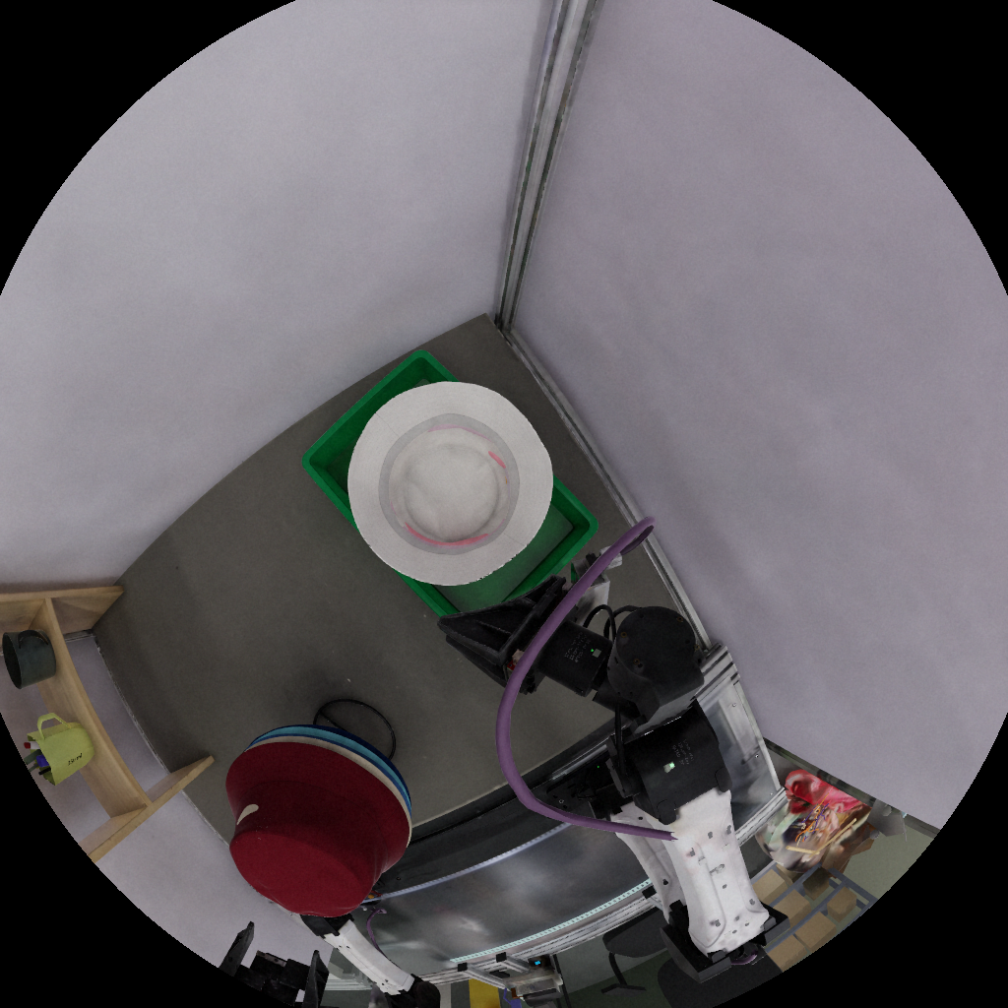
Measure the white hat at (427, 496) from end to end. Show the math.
Actual size: about 23.7 cm
Opposite edges: (367, 542), (528, 421)
Size in pixels = sqrt((528 - 367)^2 + (542 - 421)^2) = 201 px
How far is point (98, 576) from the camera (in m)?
0.419
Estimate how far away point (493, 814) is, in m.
0.509
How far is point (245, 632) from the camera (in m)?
0.507
